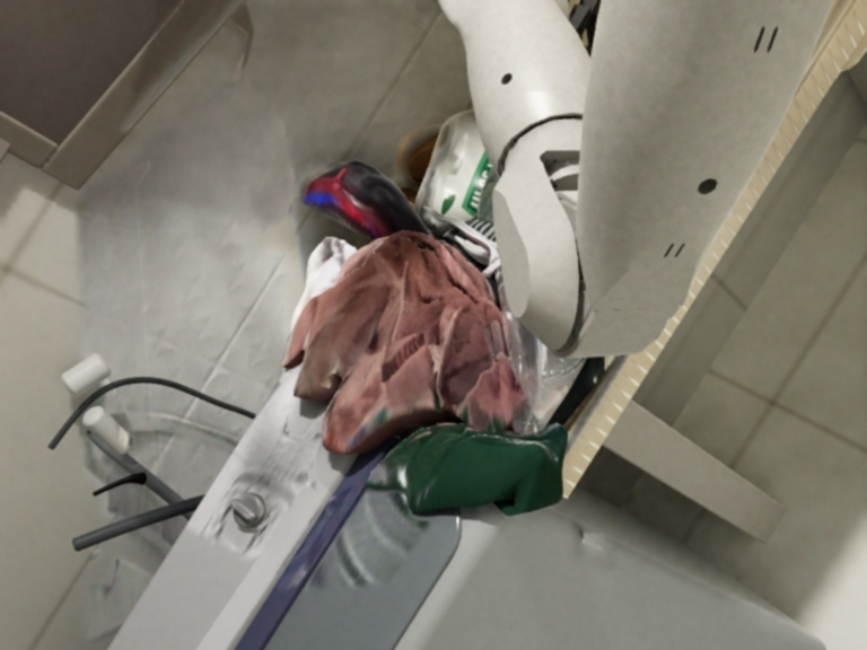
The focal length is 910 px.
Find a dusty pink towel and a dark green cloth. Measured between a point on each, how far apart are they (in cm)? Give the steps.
Dusty pink towel: pixel (377, 315), depth ≈ 105.3 cm
Dark green cloth: pixel (488, 463), depth ≈ 92.5 cm
Gap in the image plane ≈ 19.4 cm
Depth gap = 105.3 - 92.5 = 12.8 cm
Straight-line distance = √(gap in the image plane² + depth gap²) = √(19.4² + 12.8²) = 23.2 cm
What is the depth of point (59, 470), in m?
1.21
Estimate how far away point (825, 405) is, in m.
1.76
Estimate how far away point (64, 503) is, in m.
1.23
